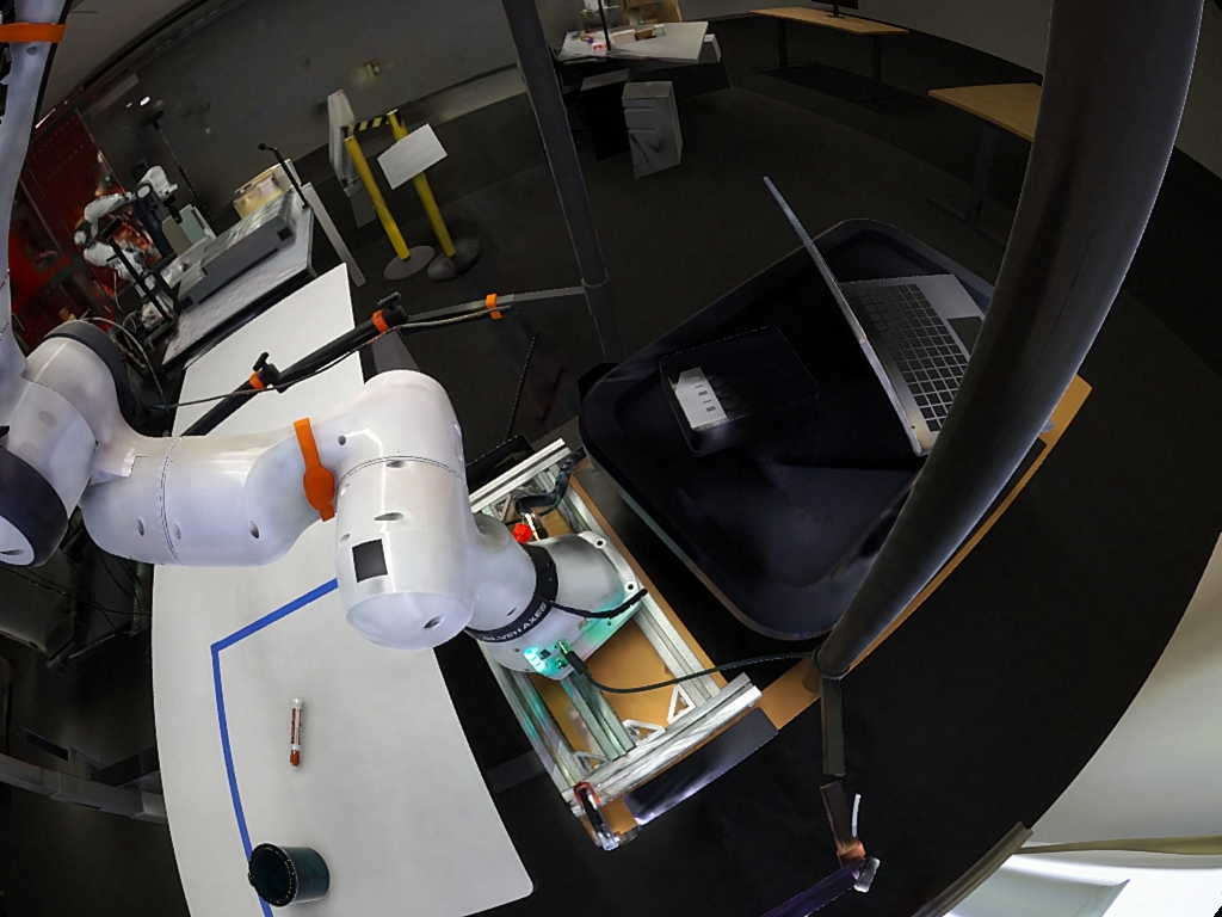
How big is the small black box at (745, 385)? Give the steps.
Actual size ≈ 16.2 cm
Edges: (672, 410), (804, 366)
Apparent size = sqrt((804 - 672)^2 + (410 - 366)^2) = 139 px
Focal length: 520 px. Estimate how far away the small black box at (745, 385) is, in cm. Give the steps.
Distance from the camera = focal length * actual size / apparent size = 520 * 16.2 / 139 = 60.6 cm
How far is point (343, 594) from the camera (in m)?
0.321
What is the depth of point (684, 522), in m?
0.521
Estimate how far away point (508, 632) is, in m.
0.536
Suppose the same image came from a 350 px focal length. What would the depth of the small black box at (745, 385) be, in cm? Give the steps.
Distance from the camera = focal length * actual size / apparent size = 350 * 16.2 / 139 = 40.8 cm
